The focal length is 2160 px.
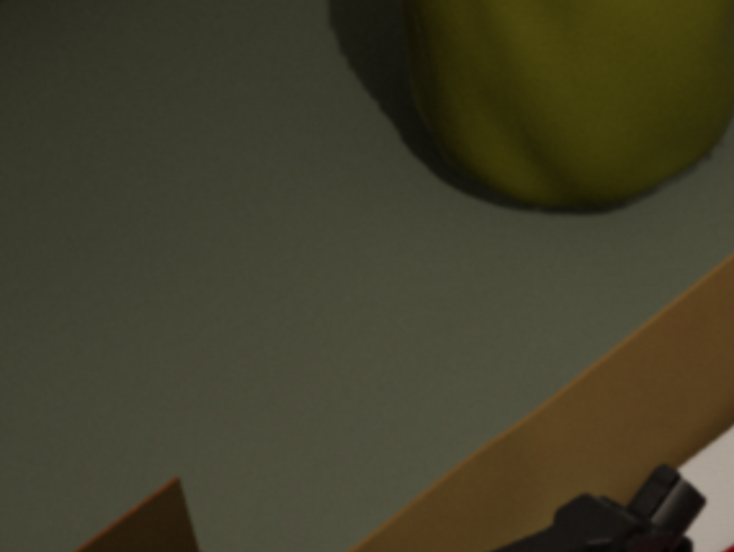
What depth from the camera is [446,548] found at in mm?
2120

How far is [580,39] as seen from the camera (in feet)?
11.03

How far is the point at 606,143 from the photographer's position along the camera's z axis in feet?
11.46

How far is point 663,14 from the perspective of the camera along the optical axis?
3.37 meters

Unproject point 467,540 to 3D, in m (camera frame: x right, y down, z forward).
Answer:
(0.100, 0.261, 2.141)

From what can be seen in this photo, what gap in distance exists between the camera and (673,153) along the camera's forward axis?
360.0 cm

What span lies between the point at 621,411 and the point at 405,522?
0.30 m

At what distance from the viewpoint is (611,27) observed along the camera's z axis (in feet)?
10.97

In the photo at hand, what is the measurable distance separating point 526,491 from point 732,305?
0.32 m

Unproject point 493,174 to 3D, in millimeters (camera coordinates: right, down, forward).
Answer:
(212, -171, 3615)

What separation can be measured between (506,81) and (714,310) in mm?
1241

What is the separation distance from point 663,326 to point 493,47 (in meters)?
1.28

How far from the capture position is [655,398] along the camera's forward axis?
2.26m

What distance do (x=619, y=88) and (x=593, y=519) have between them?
5.470 ft

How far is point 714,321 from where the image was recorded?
7.449 ft

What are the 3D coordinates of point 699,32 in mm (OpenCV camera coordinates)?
(535, -392, 3445)

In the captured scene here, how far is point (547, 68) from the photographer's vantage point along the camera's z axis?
133.98 inches
